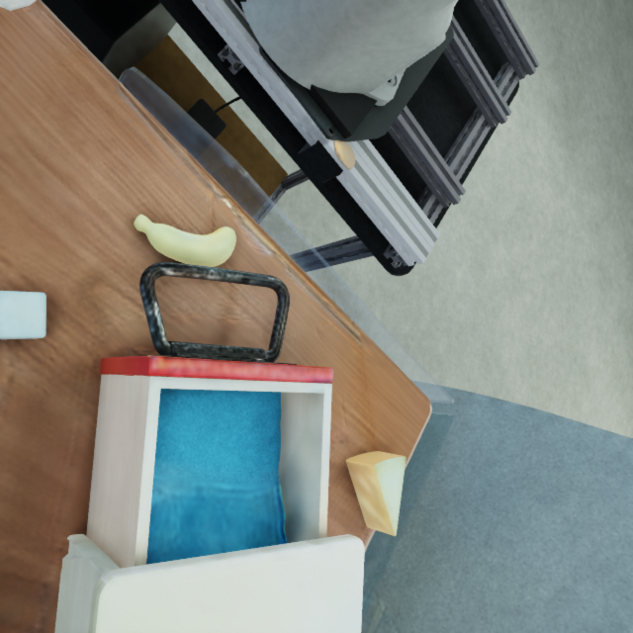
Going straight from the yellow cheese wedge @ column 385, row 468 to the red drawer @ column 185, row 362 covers 20.7 cm.
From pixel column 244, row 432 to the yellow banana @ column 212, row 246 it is 12.1 cm.
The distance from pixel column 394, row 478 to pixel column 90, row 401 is 22.9 cm.
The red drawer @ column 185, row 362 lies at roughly 27.5 cm from the camera.
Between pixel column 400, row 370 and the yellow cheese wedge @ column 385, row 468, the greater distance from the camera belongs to pixel column 400, row 370.
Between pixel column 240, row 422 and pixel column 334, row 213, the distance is 103.2 cm.
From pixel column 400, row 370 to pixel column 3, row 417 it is 30.7 cm.
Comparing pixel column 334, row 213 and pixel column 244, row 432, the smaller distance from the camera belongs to pixel column 244, row 432.
